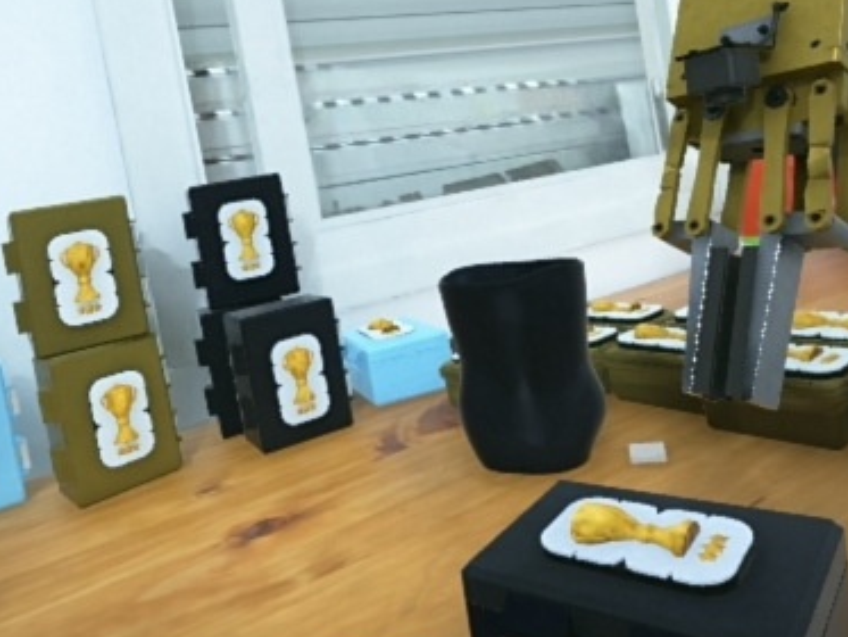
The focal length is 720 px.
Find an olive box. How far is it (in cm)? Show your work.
Location: (64, 267)
Opposite edges: (62, 202), (89, 347)
Apparent size = √((89 − 62)² + (347 − 202)²) = 147 px
Real size ≈ 11.9 cm
Distance = focal length × real size / apparent size = 720 × 11.9 / 147 = 58.3 cm
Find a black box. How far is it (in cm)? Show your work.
Location: (312, 401)
Opposite edges: (277, 300), (303, 441)
Apparent size = √((303 − 277)² + (441 − 300)²) = 143 px
Real size ≈ 12.7 cm
Distance = focal length × real size / apparent size = 720 × 12.7 / 143 = 63.9 cm
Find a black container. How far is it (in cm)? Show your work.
Location: (510, 376)
Opposite edges: (509, 261), (543, 475)
Apparent size = √((543 − 509)² + (475 − 261)²) = 217 px
Real size ≈ 16.2 cm
Distance = focal length × real size / apparent size = 720 × 16.2 / 217 = 53.8 cm
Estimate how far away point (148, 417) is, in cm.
60.4
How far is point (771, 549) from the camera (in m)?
0.265
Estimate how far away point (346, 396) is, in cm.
65.2
